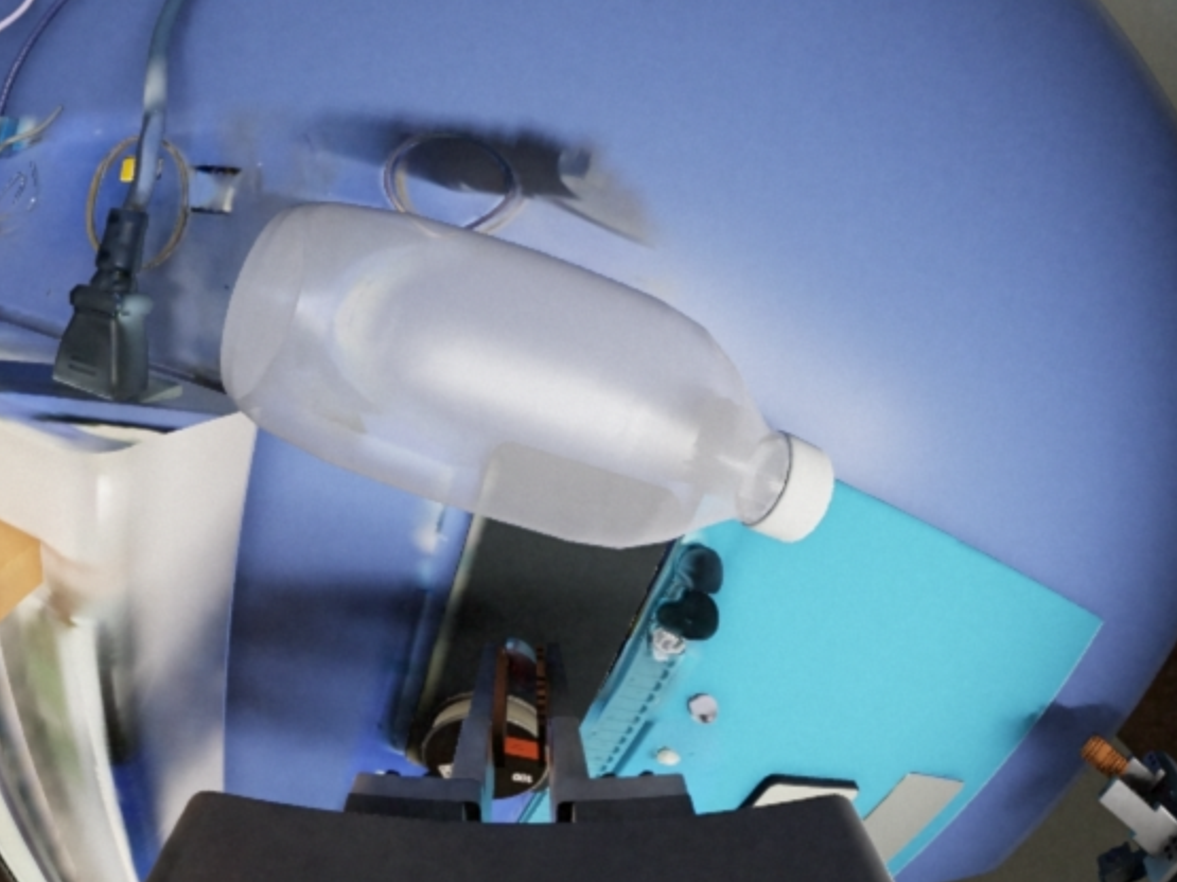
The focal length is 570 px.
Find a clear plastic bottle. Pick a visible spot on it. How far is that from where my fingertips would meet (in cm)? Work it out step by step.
Where the fingertips would meet: at (522, 663), depth: about 17.1 cm
Clear plastic bottle: at (560, 363), depth: about 11.1 cm
Ahead = object depth - fingertip depth = 11.1 - 17.1 = -6.0 cm
Right of the fingertips: about 0.8 cm
Down from the fingertips: about -7.9 cm
Total distance = sqrt(ahead^2 + right^2 + down^2) = sqrt((-6.0)^2 + 0.8^2 + (-7.9)^2) = 10.0 cm
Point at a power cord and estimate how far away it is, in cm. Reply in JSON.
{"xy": [92, 357], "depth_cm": 10.6}
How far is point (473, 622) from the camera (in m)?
0.196
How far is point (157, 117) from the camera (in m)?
0.101
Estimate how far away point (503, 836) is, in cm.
8.5
